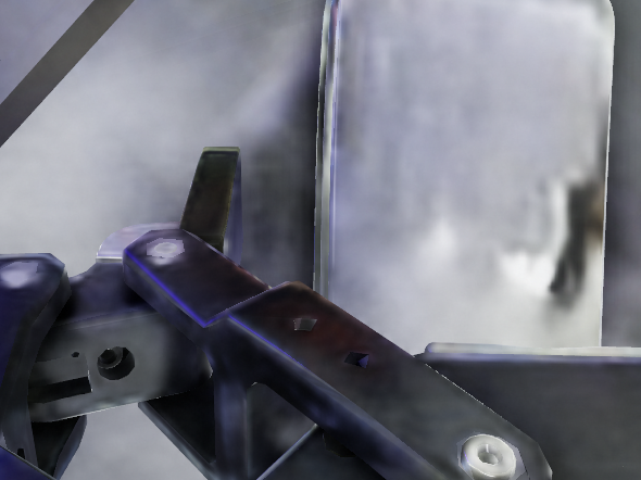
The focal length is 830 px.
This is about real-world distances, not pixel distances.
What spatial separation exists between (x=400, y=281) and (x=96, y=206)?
0.07 metres

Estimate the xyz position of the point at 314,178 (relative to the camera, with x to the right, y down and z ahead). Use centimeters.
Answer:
(-0.1, -1.4, 18.7)

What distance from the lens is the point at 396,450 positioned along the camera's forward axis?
0.260ft

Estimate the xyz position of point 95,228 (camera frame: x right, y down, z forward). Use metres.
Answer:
(-0.050, -0.003, 0.186)

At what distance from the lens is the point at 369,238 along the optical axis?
167mm

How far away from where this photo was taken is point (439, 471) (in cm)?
7.6

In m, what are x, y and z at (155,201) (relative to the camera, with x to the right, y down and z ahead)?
(-0.037, -0.009, 0.186)

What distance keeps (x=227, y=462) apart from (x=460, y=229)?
0.256 feet

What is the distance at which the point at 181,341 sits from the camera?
0.385ft

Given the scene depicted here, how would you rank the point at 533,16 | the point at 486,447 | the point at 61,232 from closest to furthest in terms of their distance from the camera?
the point at 486,447
the point at 533,16
the point at 61,232

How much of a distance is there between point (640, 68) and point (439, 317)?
0.251 feet

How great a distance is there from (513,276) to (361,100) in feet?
0.15

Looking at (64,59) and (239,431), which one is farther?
(64,59)

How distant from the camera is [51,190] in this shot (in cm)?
18.5

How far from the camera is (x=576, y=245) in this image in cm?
16.9

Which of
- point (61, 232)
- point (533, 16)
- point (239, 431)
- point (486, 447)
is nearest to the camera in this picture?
point (486, 447)

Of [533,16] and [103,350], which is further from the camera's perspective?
[533,16]

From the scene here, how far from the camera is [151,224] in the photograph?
0.13 meters

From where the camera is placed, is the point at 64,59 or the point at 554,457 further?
the point at 64,59

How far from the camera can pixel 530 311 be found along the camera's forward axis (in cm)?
16.9

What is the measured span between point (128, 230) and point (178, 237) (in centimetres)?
1.7

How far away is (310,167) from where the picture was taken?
187 mm

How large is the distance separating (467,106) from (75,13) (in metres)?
0.08
